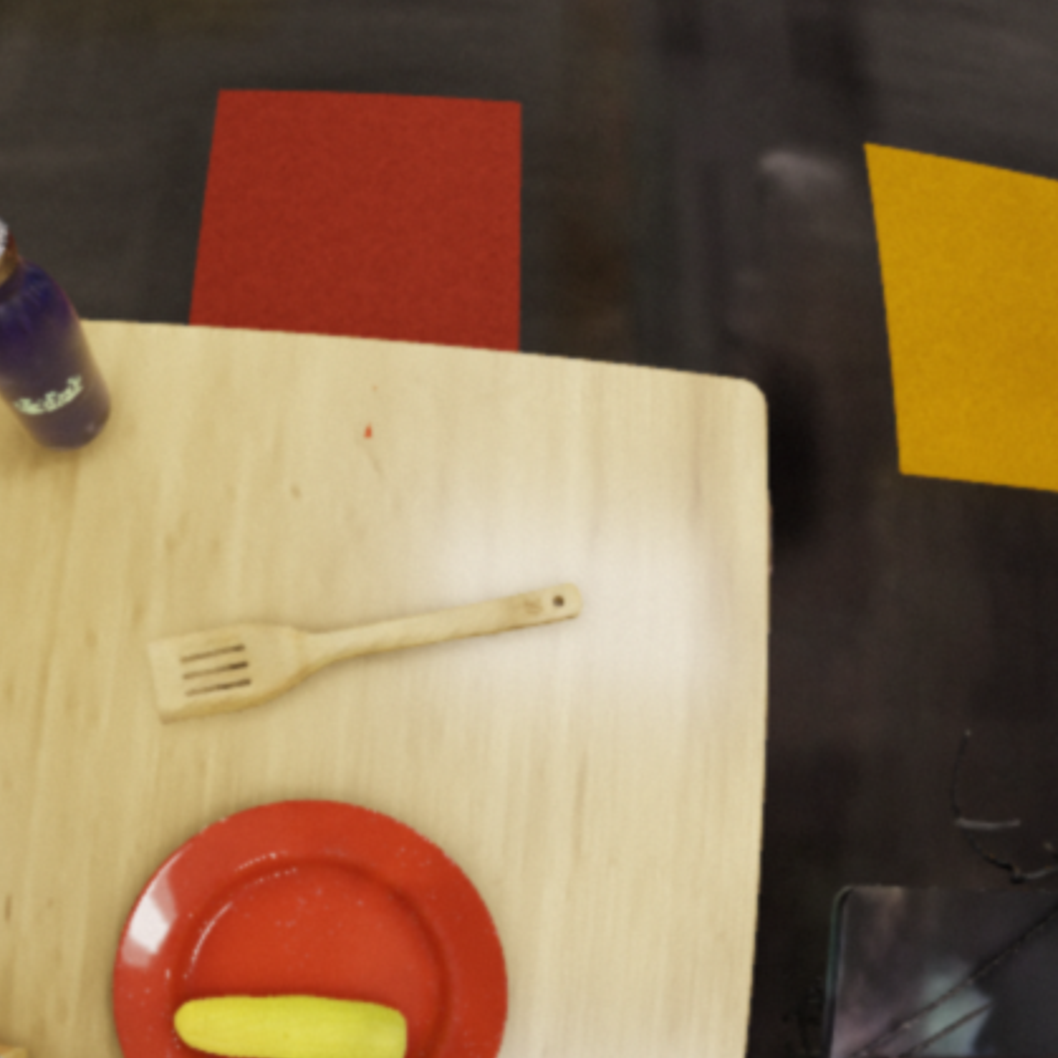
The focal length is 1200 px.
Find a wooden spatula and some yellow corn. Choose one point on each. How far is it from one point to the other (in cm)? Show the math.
Wooden spatula: pixel (286, 660), depth ≈ 80.6 cm
Yellow corn: pixel (276, 1039), depth ≈ 72.1 cm
Gap across the image ≈ 23.7 cm
Depth gap = 80.6 - 72.1 = 8.5 cm
Total distance = √(gap across the image² + depth gap²) = √(23.7² + 8.5²) = 25.2 cm
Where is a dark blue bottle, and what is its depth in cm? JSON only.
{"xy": [44, 337], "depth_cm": 68.3}
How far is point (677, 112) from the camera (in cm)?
184.6
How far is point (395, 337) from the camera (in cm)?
175.7
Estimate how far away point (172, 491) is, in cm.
84.0
